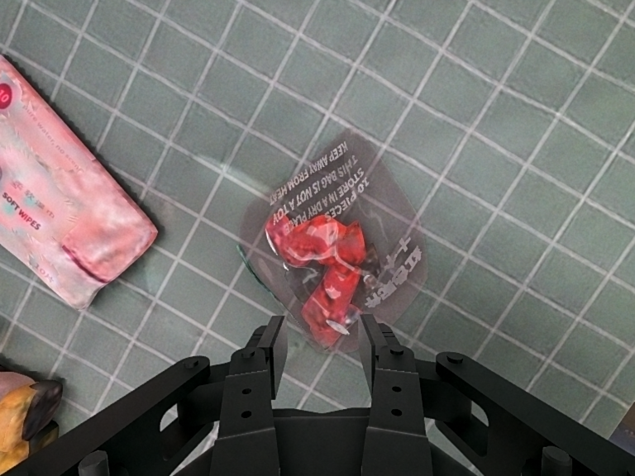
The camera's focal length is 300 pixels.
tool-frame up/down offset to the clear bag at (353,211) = 0.061 metres up
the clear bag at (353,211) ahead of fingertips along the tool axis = 0.061 metres
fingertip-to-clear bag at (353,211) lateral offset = 0.021 metres right
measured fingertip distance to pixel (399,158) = 0.143 metres
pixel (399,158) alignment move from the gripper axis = 0.057 metres right / 0.100 metres up
